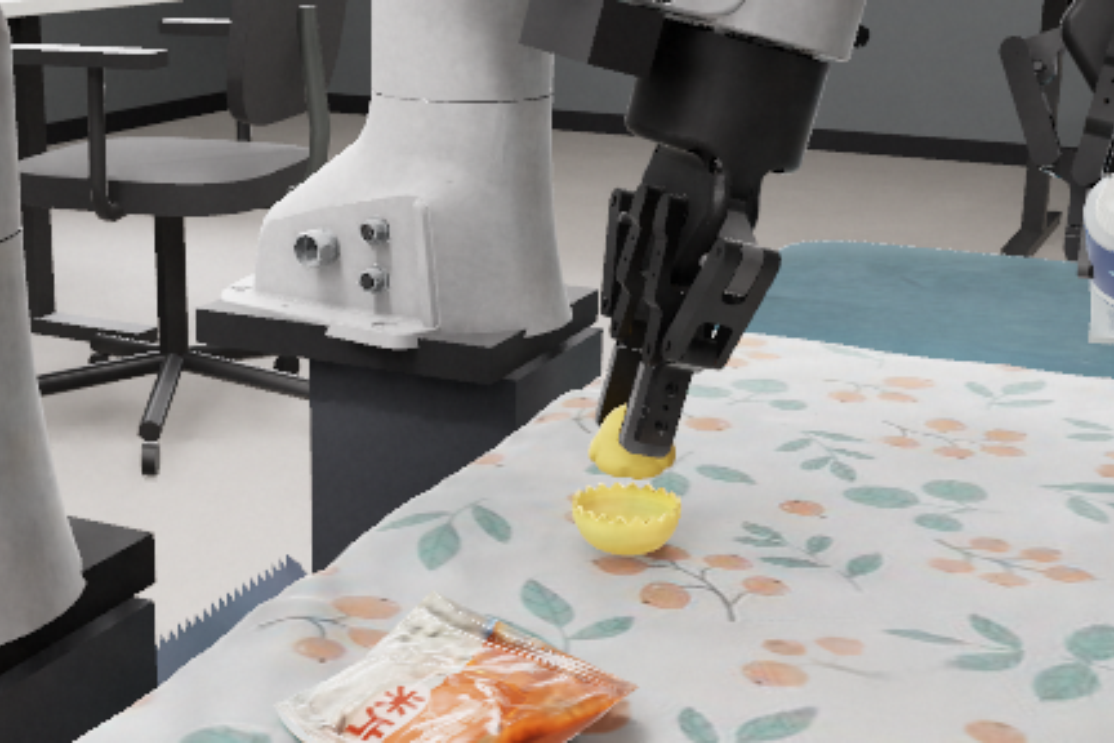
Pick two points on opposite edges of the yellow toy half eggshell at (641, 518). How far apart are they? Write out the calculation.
True size: about 4.6 cm
Opposite edges: (572, 518), (680, 518)
Size in pixels = 680 - 572 = 108 px
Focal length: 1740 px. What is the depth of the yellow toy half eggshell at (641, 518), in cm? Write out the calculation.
Depth = focal length * true size / size in pixels = 1740 * 4.6 / 108 = 74.1 cm
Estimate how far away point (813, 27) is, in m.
0.668
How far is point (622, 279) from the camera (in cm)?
73.6
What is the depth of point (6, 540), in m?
0.623
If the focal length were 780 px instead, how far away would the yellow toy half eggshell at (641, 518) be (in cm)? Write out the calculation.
Depth = focal length * true size / size in pixels = 780 * 4.6 / 108 = 33.2 cm
